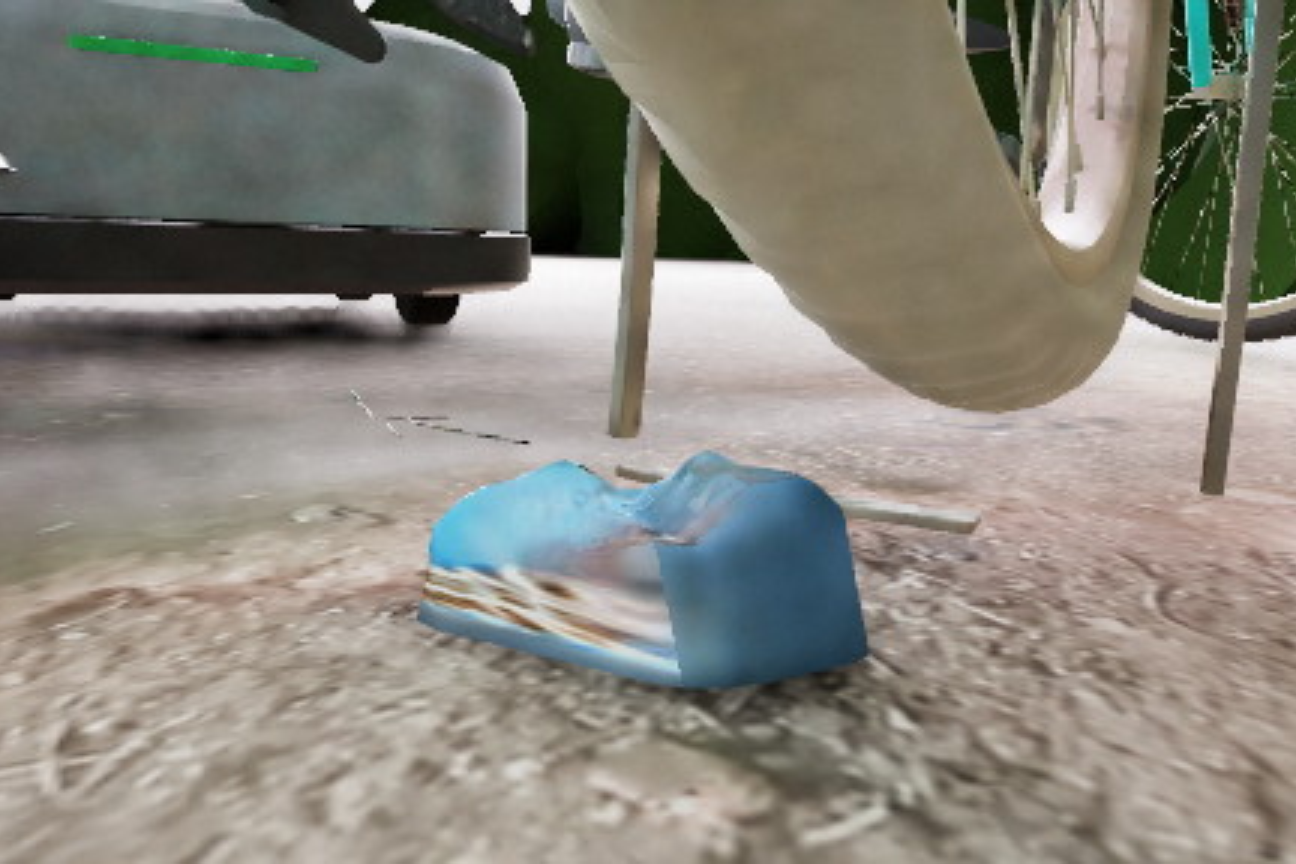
- how wide the crumpled blue wrapper is? A rough figure will do.
- about 2 in
- In the actual world, the crumpled blue wrapper seen at (541, 541) is how far from the turquoise bicycle seen at (994, 307)? A rough figure will do.
- about 4 in
- What's the span of the crumpled blue wrapper along its longest direction? A rough figure will do.
- about 4 in
- Which one is deeper in the image, the crumpled blue wrapper or the turquoise bicycle?
- the crumpled blue wrapper
